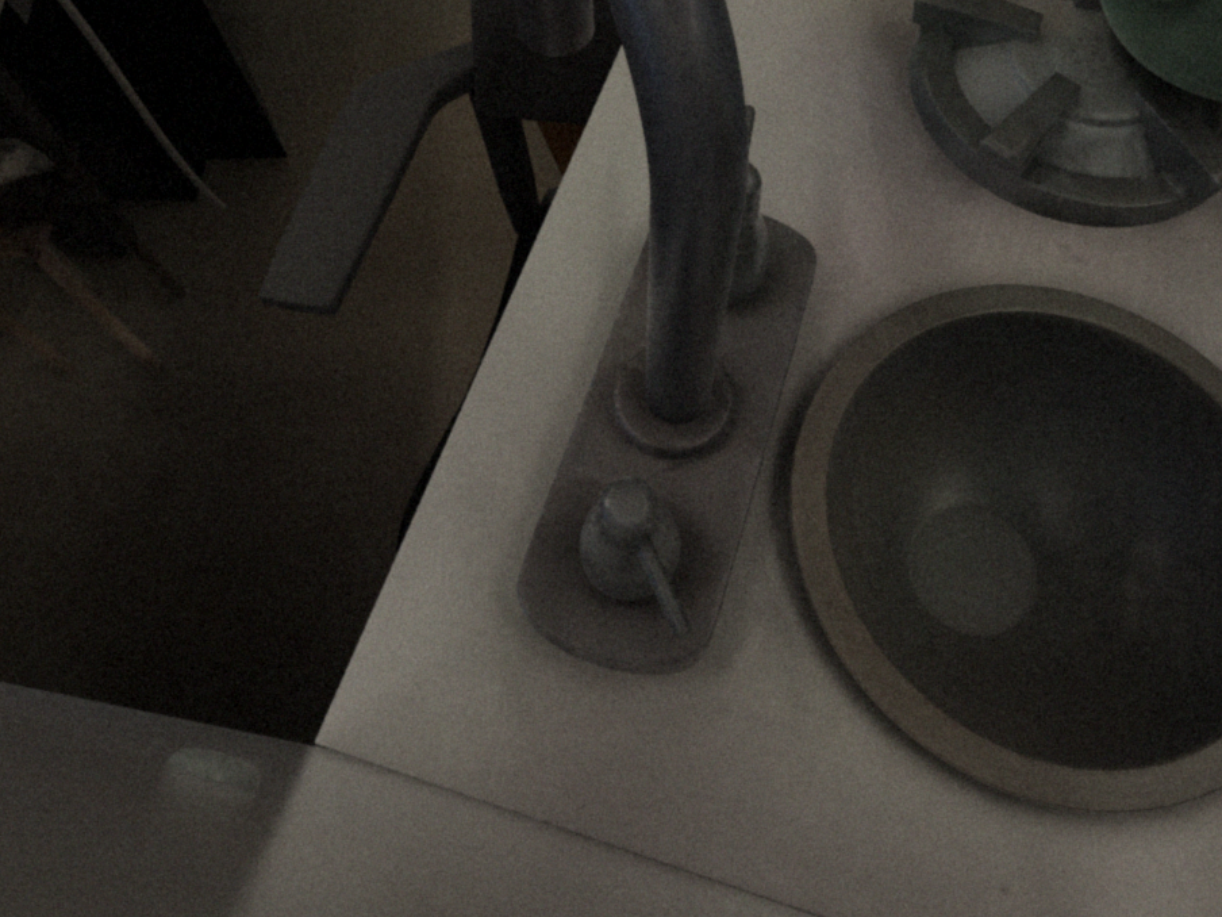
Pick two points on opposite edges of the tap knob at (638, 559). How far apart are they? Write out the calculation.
Real size ≈ 2.6 cm
Edges: (582, 567), (679, 554)
Apparent size = √((679 - 582)² + (567 - 554)²) = 98 px
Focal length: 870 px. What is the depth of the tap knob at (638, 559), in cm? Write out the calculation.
Depth = focal length · real size / apparent size = 870 · 2.6 / 98 = 23.1 cm
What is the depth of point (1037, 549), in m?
0.33
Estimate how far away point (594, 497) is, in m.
0.26
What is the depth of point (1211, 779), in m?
0.24
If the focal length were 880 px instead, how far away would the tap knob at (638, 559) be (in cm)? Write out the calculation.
Depth = focal length · real size / apparent size = 880 · 2.6 / 98 = 23.3 cm
